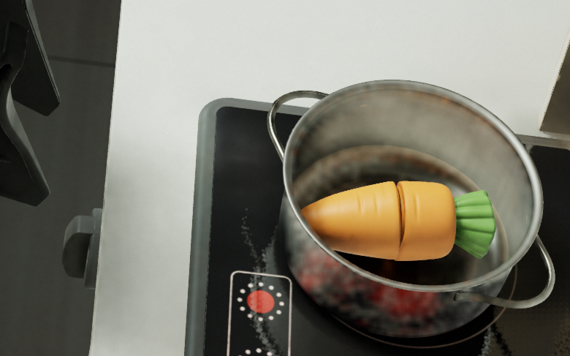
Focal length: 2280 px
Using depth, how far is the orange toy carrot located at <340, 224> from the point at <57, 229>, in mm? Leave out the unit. 728
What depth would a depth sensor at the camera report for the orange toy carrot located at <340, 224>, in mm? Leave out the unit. 1048
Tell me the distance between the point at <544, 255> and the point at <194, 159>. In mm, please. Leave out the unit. 178
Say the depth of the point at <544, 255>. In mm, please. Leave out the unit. 1040
